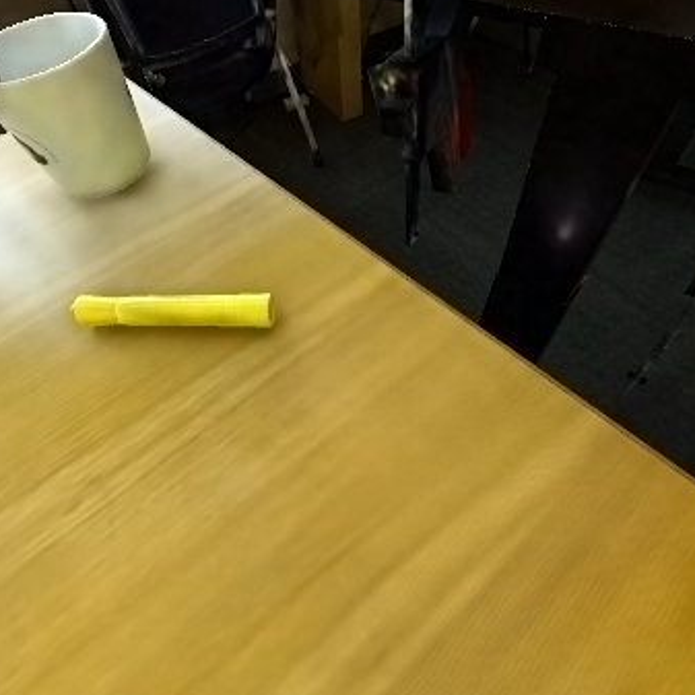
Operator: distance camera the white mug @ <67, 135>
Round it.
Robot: 28 centimeters
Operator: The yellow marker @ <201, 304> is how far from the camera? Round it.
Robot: 24 centimeters
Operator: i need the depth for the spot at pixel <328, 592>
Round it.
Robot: 17 centimeters
